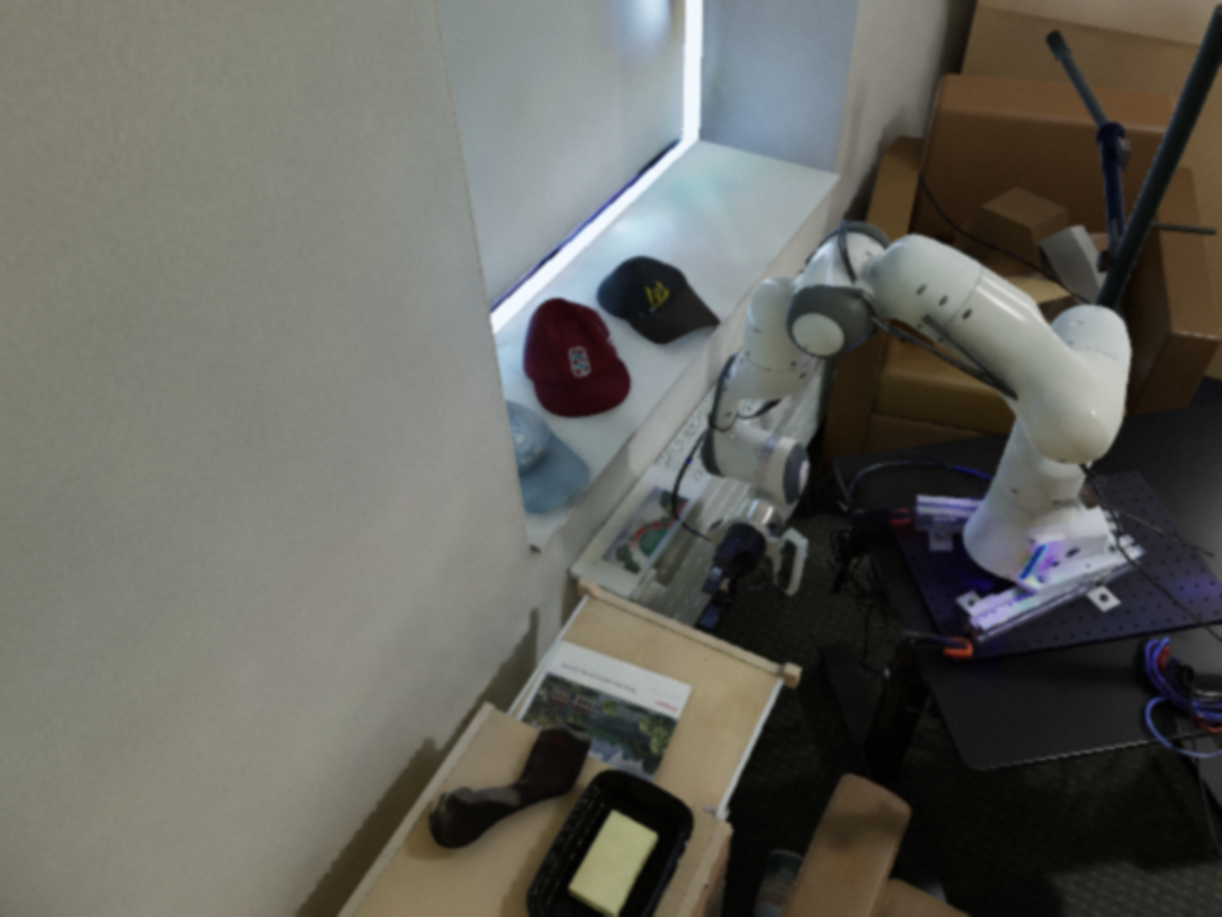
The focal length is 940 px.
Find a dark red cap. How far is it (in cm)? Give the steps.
Pixel: (579, 362)
Endpoints: (543, 302), (596, 414)
Apparent size = sqrt((596 - 543)^2 + (414 - 302)^2) = 124 px
Physical size: about 23.8 cm
Depth = focal length * physical size / apparent size = 940 * 23.8 / 124 = 180.4 cm
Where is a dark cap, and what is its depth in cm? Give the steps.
Pixel: (627, 295)
Endpoints: (634, 330), (685, 278)
Apparent size = sqrt((685 - 634)^2 + (330 - 278)^2) = 73 px
Physical size: about 15.2 cm
Depth = focal length * physical size / apparent size = 940 * 15.2 / 73 = 195.7 cm
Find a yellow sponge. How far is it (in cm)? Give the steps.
Pixel: (613, 854)
Endpoints: (590, 906), (636, 823)
Apparent size = sqrt((636 - 590)^2 + (906 - 823)^2) = 95 px
Physical size: about 11.7 cm
Depth = focal length * physical size / apparent size = 940 * 11.7 / 95 = 115.8 cm
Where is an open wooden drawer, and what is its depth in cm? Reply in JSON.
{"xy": [652, 637], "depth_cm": 150.7}
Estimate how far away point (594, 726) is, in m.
1.401
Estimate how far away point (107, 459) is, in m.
0.782
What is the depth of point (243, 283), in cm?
83.9
